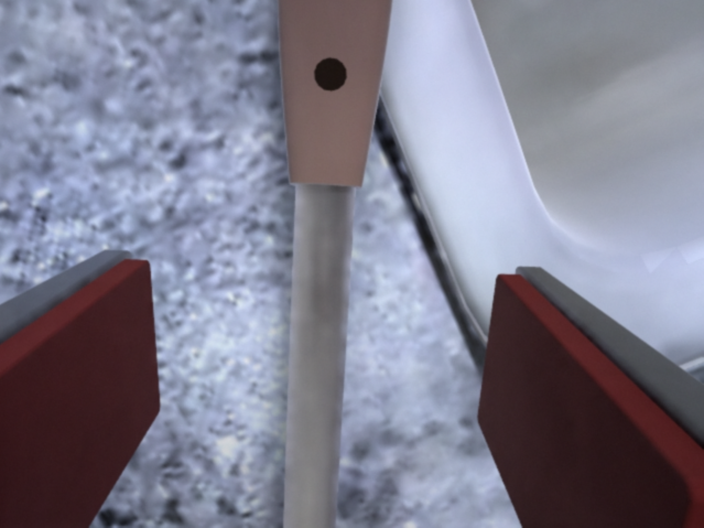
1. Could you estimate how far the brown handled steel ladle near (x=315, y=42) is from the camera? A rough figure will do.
11 centimetres
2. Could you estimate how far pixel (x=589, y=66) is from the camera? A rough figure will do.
31 centimetres
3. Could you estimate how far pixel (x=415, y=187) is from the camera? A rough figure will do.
14 centimetres
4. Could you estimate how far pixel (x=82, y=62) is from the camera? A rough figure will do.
13 centimetres
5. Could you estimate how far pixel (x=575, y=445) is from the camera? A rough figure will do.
4 centimetres
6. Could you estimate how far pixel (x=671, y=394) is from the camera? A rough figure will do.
4 centimetres
